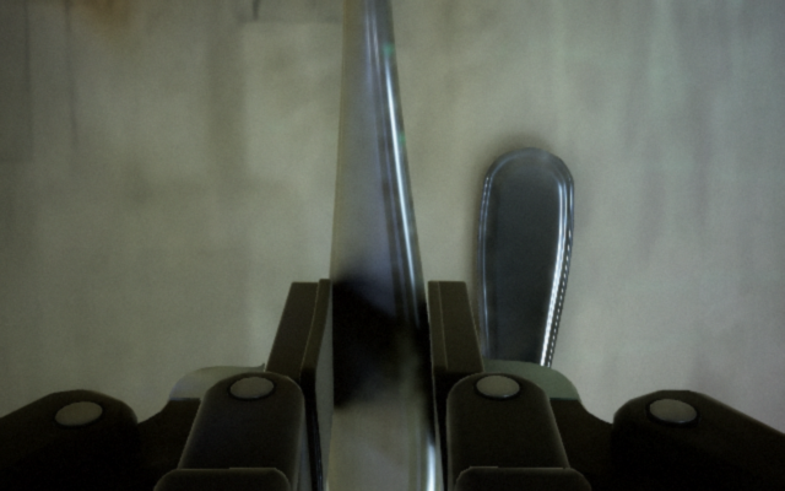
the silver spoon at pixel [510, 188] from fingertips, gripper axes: 29 mm right, 11 mm up, 56 mm forward
